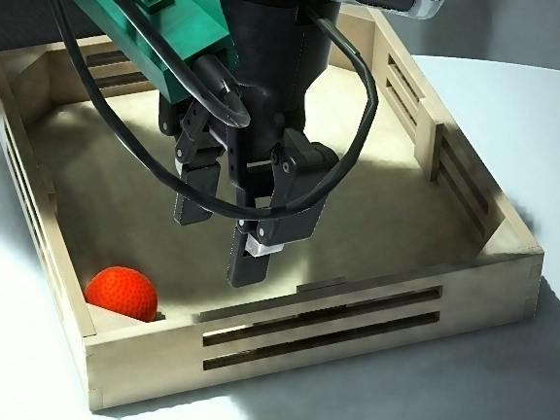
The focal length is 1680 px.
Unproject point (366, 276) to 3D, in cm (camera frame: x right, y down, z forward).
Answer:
(5.4, 4.2, 105.1)

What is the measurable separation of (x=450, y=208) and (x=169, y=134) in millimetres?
261

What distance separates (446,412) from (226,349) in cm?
13.3

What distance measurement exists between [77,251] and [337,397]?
0.660ft

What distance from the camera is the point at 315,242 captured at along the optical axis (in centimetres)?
107.5

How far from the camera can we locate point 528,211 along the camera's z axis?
3.654 ft

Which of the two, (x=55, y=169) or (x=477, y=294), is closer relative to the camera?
(x=477, y=294)

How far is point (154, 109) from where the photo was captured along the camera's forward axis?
3.879 ft

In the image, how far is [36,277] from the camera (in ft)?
3.447

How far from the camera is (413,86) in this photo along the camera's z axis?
1.139m

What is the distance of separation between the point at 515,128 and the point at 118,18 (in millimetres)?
497

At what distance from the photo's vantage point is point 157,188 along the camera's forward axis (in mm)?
1114

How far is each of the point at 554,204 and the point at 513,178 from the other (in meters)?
0.037

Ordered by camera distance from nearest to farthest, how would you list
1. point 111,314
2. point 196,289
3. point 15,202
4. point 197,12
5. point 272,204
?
1. point 197,12
2. point 272,204
3. point 111,314
4. point 196,289
5. point 15,202

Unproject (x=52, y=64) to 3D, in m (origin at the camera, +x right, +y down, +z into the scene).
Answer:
(-0.157, -0.101, 1.159)

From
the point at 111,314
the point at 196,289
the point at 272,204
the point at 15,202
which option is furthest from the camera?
the point at 15,202

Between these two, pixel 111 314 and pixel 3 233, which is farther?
pixel 3 233

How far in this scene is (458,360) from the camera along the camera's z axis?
1003mm

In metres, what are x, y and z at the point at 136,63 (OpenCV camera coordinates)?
(-0.064, -0.066, 0.752)

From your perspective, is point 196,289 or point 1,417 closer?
point 1,417

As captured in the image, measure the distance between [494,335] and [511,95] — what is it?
256 millimetres

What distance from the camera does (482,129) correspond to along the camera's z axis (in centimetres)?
118.3

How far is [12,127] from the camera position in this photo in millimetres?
1081
